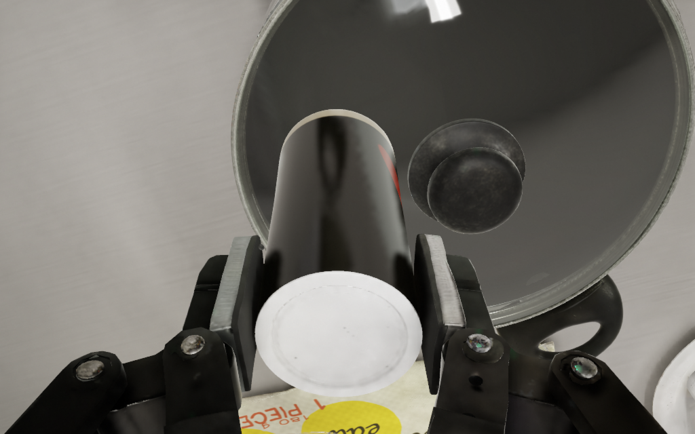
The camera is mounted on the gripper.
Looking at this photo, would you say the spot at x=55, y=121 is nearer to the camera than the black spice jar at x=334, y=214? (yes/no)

No.

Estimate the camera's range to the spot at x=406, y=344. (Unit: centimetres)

I'd estimate 14.8 centimetres.

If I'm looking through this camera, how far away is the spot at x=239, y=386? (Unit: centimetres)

Approximately 13.1 centimetres.

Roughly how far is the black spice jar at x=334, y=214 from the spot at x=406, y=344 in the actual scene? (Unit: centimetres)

That's roughly 3.7 centimetres.

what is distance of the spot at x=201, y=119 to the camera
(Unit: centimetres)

It's 43.3 centimetres away.

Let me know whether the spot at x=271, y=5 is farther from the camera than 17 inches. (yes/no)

No.

